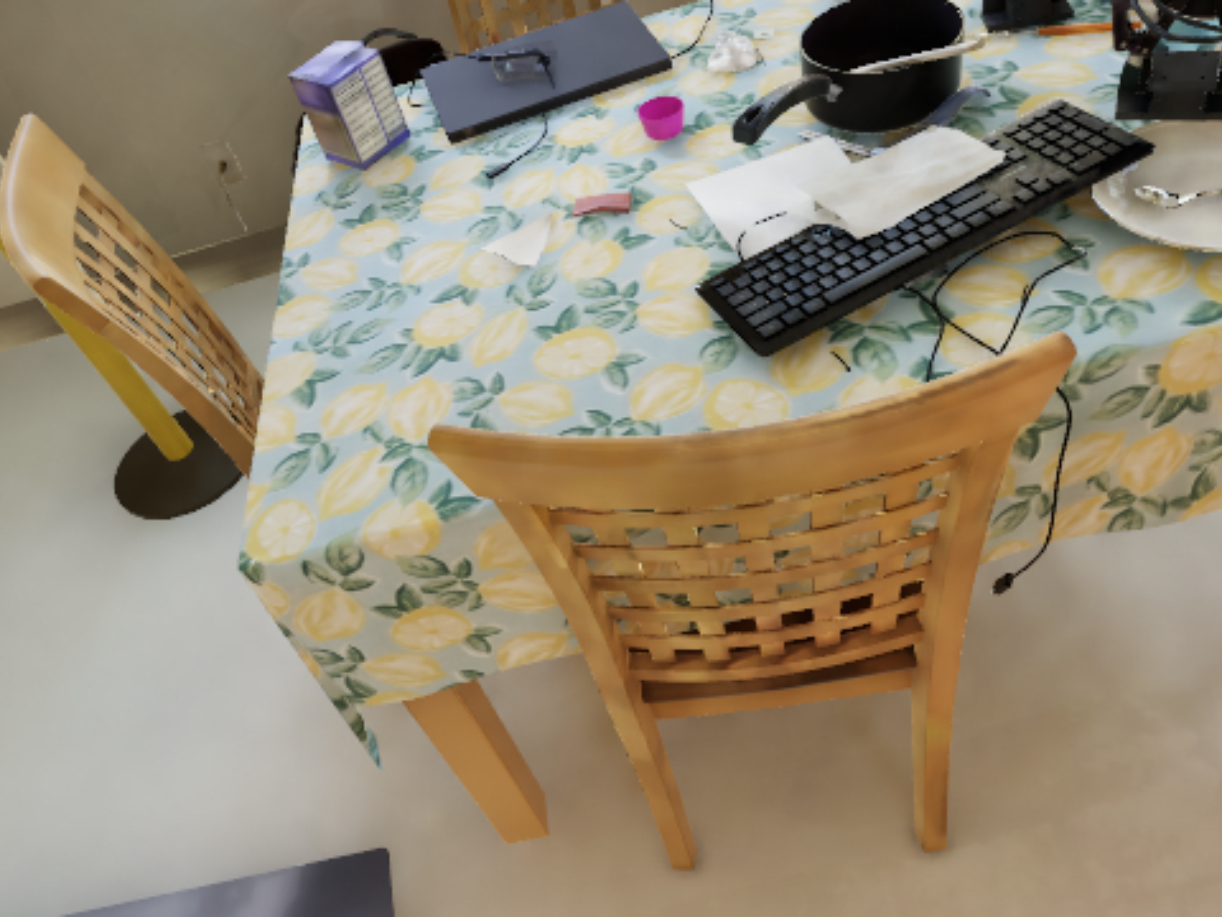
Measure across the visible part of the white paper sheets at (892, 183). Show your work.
True size: about 19.3 cm
Edges: (809, 219), (985, 145)
Apparent size = sqrt((985 - 809)^2 + (219 - 145)^2) = 191 px
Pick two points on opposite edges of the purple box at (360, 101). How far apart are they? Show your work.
True size: about 12.4 cm
Edges: (310, 124), (391, 87)
Apparent size = sqrt((391 - 310)^2 + (124 - 87)^2) = 89 px
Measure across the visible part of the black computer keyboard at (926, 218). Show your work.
True size: about 44.8 cm
Edges: (727, 323), (1111, 122)
Apparent size = sqrt((1111 - 727)^2 + (323 - 122)^2) = 433 px
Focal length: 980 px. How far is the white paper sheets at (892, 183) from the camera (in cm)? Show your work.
Distance from the camera = focal length * true size / apparent size = 980 * 19.3 / 191 = 99.0 cm
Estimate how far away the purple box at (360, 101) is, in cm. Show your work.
Distance from the camera = focal length * true size / apparent size = 980 * 12.4 / 89 = 136.5 cm
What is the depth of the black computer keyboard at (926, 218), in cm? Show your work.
Distance from the camera = focal length * true size / apparent size = 980 * 44.8 / 433 = 101.4 cm
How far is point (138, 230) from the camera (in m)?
1.36
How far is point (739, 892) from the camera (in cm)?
135.2
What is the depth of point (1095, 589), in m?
1.53
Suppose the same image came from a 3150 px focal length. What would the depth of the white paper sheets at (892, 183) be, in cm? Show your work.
Distance from the camera = focal length * true size / apparent size = 3150 * 19.3 / 191 = 318.3 cm
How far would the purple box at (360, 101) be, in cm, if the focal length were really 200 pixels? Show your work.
Distance from the camera = focal length * true size / apparent size = 200 * 12.4 / 89 = 27.9 cm
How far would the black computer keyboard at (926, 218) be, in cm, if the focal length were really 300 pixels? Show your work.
Distance from the camera = focal length * true size / apparent size = 300 * 44.8 / 433 = 31.0 cm
